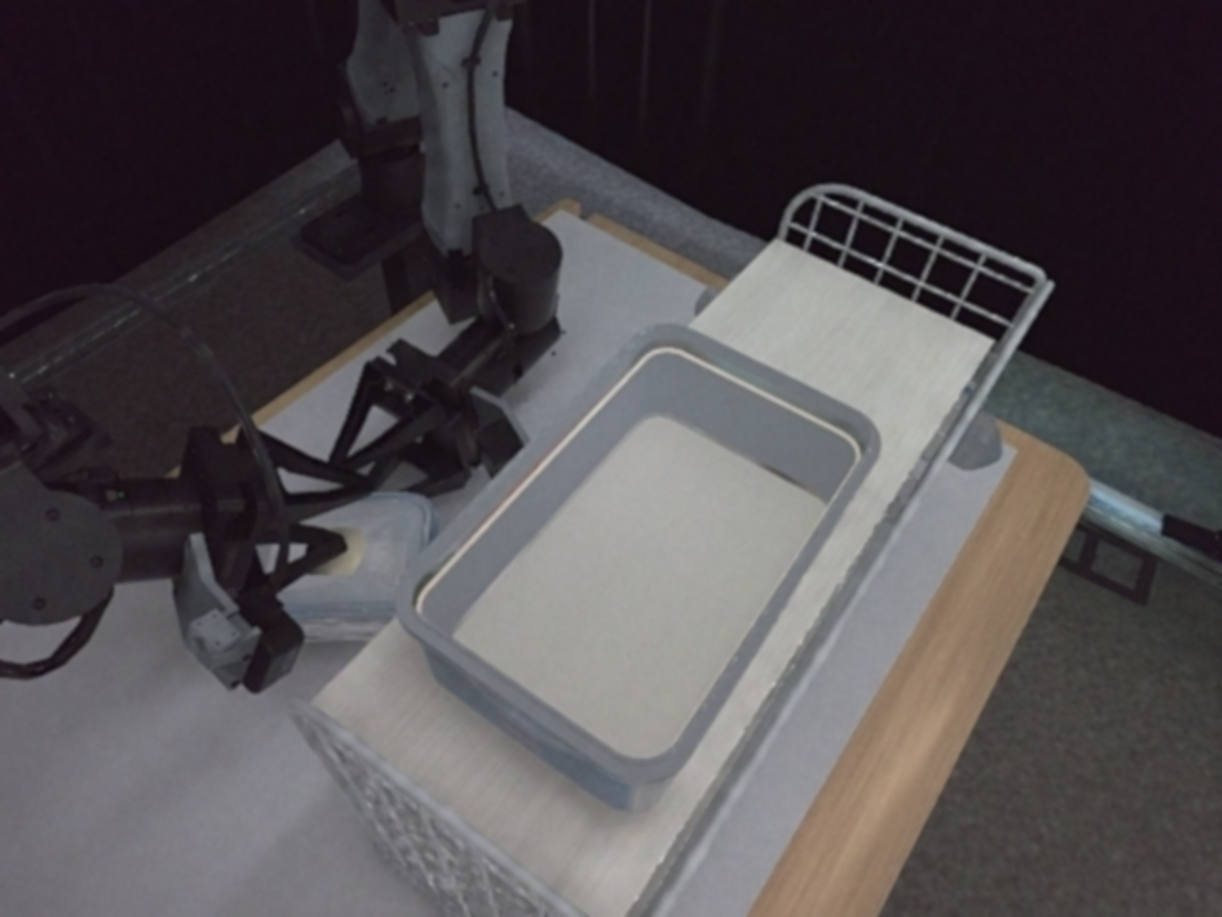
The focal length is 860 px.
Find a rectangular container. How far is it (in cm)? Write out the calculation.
Pixel: (631, 547)
Opposite edges: (500, 731), (760, 363)
Size in pixels = sqrt((760 - 500)^2 + (731 - 363)^2) = 451 px
True size: about 19.7 cm
Depth = focal length * true size / size in pixels = 860 * 19.7 / 451 = 37.6 cm
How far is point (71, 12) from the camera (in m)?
1.353
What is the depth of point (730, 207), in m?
1.724
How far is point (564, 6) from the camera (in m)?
1.678
